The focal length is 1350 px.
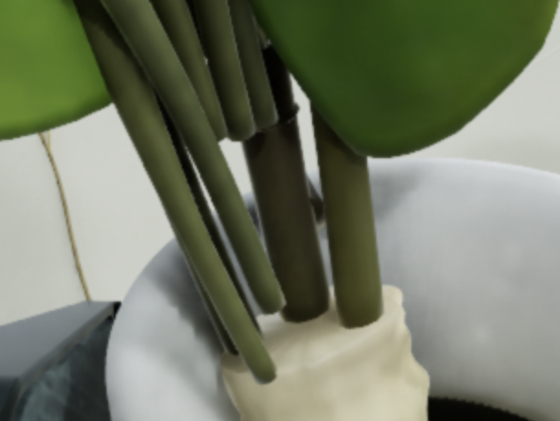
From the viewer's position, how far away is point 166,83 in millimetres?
81

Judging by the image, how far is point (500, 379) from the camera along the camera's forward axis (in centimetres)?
10.7

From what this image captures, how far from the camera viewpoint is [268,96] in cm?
8.7

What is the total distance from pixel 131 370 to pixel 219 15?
0.02 m

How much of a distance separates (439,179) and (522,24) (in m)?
0.02

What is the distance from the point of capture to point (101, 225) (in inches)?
15.18

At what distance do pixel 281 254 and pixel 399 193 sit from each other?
0.01m

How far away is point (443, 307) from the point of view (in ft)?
0.35

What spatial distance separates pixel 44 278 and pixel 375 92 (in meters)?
0.29

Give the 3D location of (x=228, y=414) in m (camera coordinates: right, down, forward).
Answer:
(-0.004, 0.014, 0.095)

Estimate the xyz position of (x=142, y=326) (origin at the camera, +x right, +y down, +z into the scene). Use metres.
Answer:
(-0.009, 0.008, 0.091)

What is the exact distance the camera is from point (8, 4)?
0.08 m

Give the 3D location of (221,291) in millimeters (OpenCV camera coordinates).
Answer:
(-4, 5, 87)

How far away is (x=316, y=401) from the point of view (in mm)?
93

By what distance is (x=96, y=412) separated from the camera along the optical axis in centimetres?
9.8

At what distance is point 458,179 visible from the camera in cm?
10.6

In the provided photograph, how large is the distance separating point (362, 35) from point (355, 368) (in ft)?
0.08
